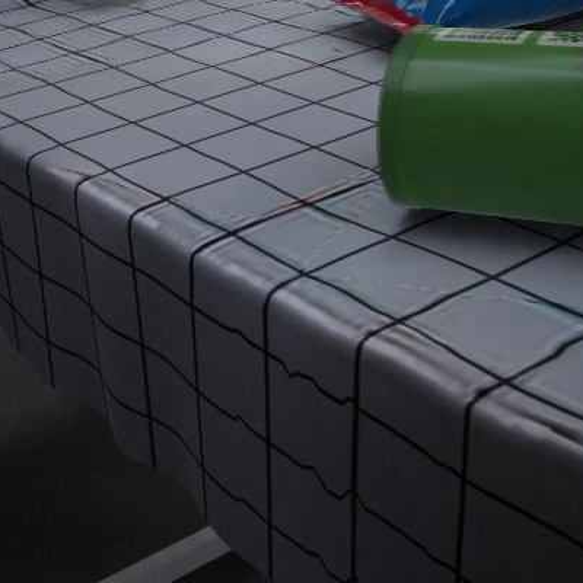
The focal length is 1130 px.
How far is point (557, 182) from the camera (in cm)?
37.0
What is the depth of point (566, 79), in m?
0.36
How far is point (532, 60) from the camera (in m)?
0.37
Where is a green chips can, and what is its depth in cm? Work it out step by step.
Location: (554, 110)
Opposite edges: (567, 224), (575, 32)
Span in pixels = √((575 − 567)² + (224 − 32)²) = 192 px
Real span ≈ 6.4 cm
Distance from the camera = focal length × real span / span in pixels = 1130 × 6.4 / 192 = 37.7 cm
